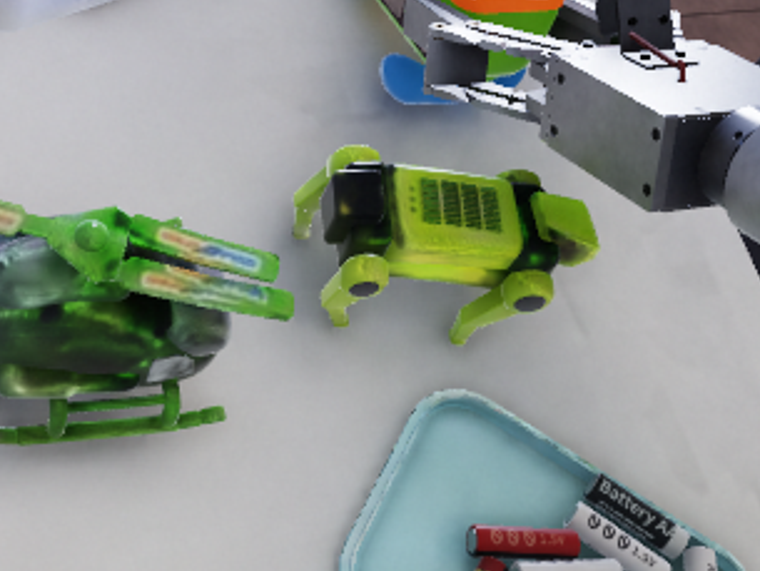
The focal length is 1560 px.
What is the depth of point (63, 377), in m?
0.598
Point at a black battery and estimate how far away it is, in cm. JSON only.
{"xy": [671, 539], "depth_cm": 69.9}
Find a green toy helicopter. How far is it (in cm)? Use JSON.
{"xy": [143, 300], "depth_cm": 60.0}
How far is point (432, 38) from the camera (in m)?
0.689
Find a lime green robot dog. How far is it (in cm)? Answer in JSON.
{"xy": [377, 243], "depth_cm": 66.6}
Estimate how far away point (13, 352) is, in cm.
58.8
